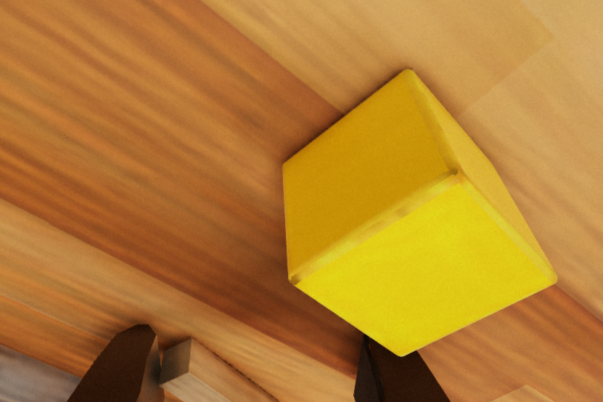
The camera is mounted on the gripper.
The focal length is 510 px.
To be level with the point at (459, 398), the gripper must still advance 0.6 cm.
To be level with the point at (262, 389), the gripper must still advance 0.5 cm.
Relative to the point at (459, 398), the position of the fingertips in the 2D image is higher.
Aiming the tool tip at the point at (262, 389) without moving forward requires 0.1 cm right and 2.0 cm down.
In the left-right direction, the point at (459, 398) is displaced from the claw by 6.0 cm right.
